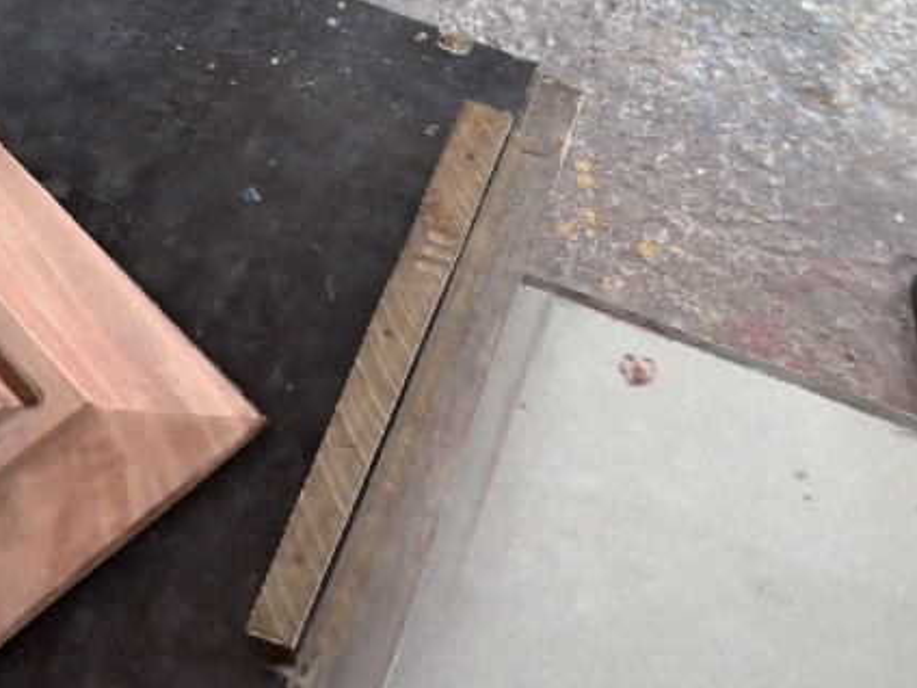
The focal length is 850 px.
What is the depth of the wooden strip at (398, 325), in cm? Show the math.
Real size ≈ 24.1 cm
Edge pixels: (267, 640), (490, 106)
Size in the image = sqrt((490 - 267)^2 + (640 - 106)^2) = 579 px
Distance = focal length * real size / size in the image = 850 * 24.1 / 579 = 35.4 cm
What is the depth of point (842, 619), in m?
0.351
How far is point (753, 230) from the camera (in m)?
0.699
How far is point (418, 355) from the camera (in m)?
0.344
